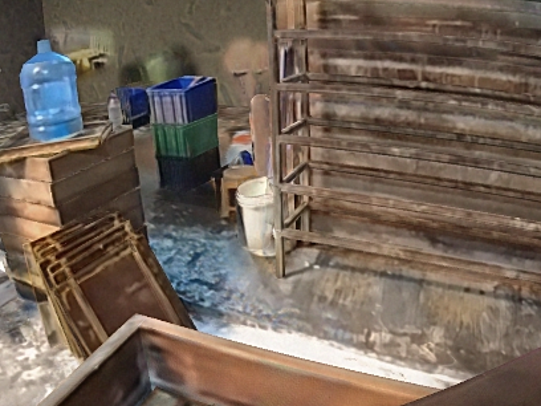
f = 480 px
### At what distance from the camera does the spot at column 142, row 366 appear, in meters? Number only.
0.482

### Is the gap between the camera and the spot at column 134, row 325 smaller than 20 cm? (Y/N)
N

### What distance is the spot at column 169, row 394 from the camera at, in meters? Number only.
0.485

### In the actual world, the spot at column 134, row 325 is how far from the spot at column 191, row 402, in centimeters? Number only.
10.2

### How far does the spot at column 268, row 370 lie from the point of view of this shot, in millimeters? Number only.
425

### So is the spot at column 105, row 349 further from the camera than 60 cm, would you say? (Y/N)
N

